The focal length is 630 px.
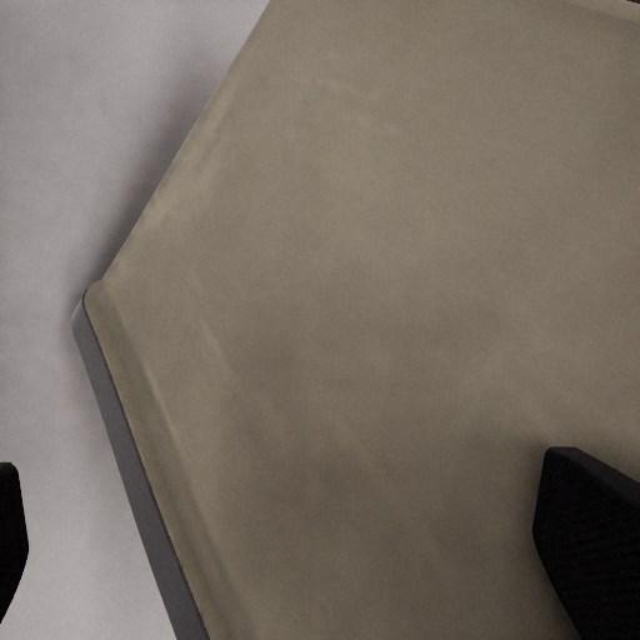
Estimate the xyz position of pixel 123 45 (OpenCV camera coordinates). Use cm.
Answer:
(-12.4, -17.3, 39.8)

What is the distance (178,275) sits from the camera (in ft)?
0.838

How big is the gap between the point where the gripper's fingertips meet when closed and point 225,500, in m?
0.082

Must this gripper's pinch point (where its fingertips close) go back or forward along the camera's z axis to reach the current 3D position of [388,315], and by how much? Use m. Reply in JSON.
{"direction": "forward", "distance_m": 0.049}

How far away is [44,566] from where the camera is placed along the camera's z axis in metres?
0.330

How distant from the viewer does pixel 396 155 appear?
18.5 centimetres

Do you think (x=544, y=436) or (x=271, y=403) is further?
(x=271, y=403)

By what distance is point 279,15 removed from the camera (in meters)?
0.255

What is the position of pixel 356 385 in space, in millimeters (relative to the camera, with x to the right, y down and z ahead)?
(10, 18, 169)

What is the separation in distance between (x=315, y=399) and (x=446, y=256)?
5.4 cm

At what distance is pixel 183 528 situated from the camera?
20.7cm

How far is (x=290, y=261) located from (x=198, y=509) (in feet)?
0.280

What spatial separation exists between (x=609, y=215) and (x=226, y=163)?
6.26 inches

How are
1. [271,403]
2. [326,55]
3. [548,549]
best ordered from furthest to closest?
1. [326,55]
2. [271,403]
3. [548,549]

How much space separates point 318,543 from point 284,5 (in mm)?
206

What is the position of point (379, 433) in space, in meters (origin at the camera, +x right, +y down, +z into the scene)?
(0.015, 0.028, 0.159)

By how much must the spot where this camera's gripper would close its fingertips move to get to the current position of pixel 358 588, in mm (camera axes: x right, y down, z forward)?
(15, 31, 32)

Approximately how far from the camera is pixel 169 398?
235 millimetres

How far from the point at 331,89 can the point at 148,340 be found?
122mm

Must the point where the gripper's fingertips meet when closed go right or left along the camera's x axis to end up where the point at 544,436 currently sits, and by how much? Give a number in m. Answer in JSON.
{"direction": "right", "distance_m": 0.052}

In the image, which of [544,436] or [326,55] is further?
[326,55]

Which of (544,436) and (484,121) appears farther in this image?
(484,121)

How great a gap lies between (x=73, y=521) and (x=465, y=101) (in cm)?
29.5

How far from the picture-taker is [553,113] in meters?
0.152

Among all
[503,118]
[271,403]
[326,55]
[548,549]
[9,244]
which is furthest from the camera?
[9,244]

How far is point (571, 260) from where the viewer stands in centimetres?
13.7

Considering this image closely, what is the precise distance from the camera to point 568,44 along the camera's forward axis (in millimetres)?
154
